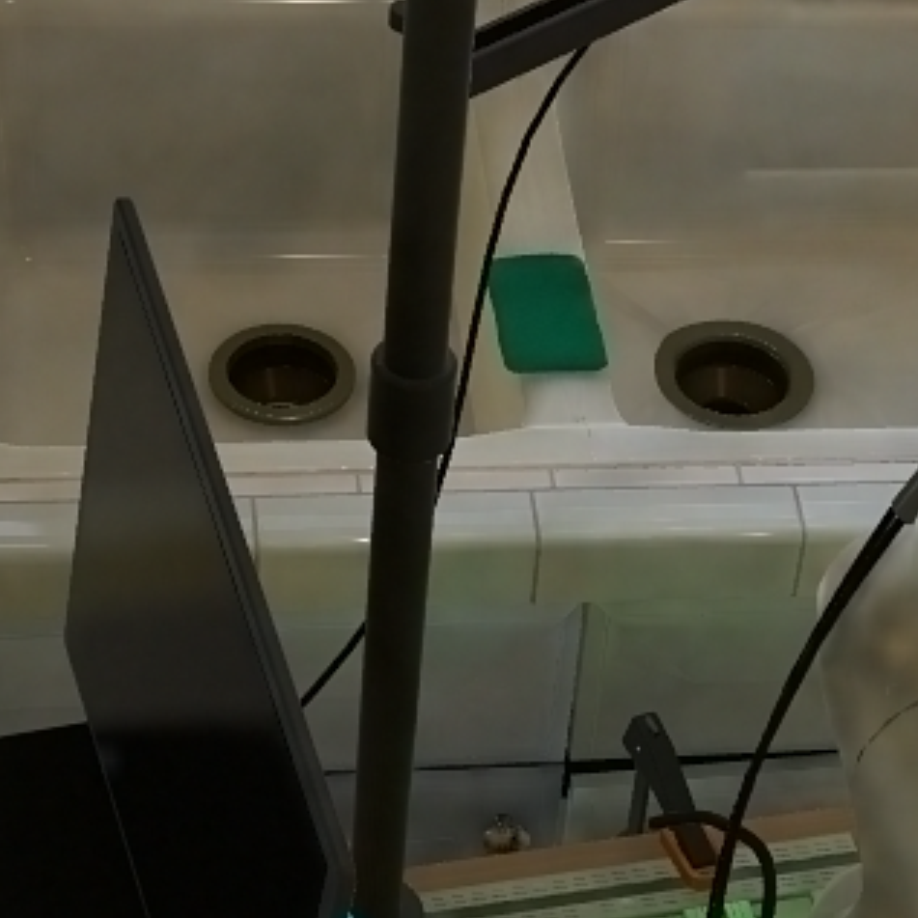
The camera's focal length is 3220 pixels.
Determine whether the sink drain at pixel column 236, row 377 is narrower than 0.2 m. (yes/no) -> yes
